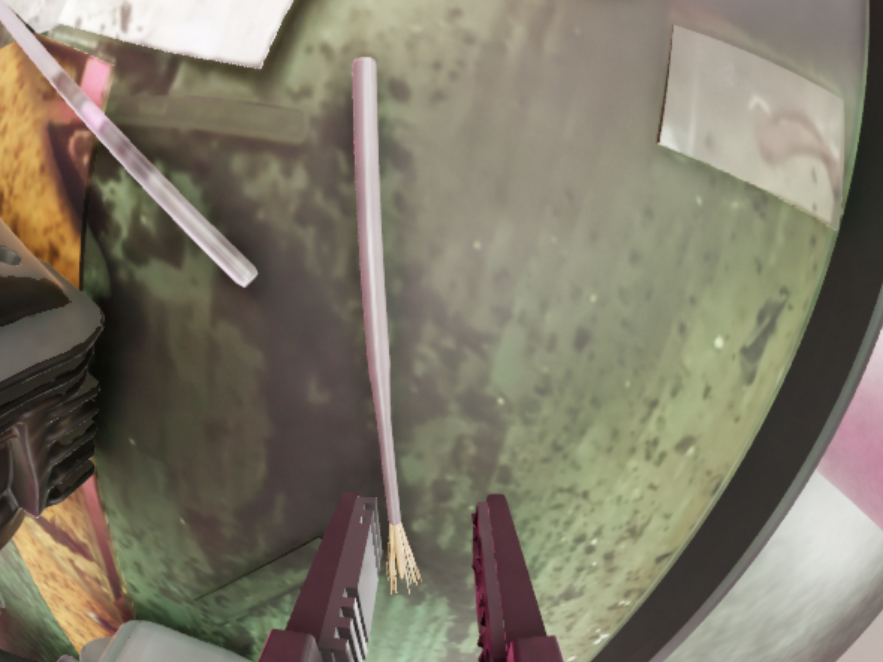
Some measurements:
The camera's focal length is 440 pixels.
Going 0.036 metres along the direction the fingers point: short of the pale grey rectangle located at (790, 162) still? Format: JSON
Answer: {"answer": false}
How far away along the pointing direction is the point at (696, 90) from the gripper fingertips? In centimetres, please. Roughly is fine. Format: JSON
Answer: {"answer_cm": 2}
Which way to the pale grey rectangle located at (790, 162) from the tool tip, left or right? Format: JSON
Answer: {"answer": "right"}
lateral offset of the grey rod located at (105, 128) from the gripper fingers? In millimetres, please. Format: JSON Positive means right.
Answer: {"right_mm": -75}
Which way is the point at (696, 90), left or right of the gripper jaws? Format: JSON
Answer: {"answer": "right"}
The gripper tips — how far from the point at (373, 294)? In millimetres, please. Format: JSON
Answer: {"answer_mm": 49}
